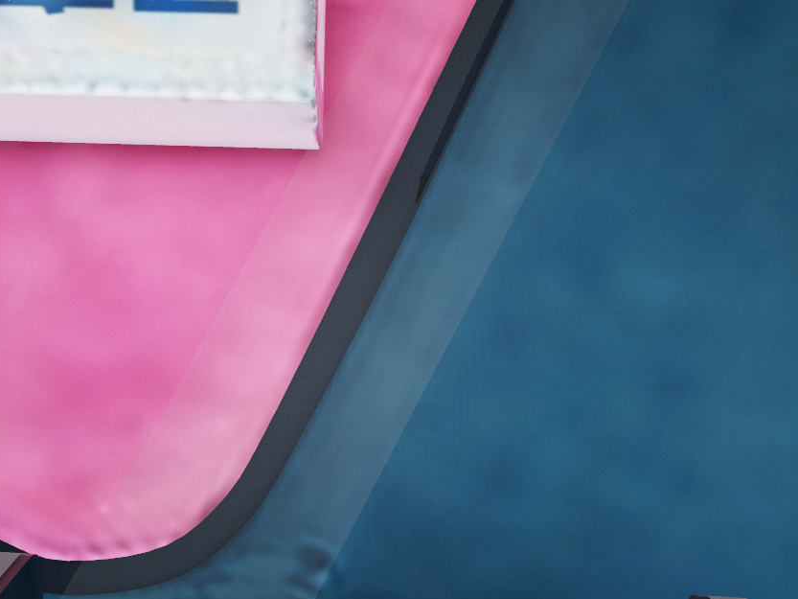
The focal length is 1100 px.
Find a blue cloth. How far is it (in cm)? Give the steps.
Location: (169, 559)
Opposite edges: (219, 310), (410, 415)
Span in pixels = sqrt((410 - 219)^2 + (415 - 310)^2) = 218 px
Real span ≈ 5.1 cm
Distance from the camera = focal length * real span / span in pixels = 1100 * 5.1 / 218 = 25.7 cm
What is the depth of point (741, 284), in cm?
26.2
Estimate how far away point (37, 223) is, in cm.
25.9
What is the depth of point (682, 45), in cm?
26.8
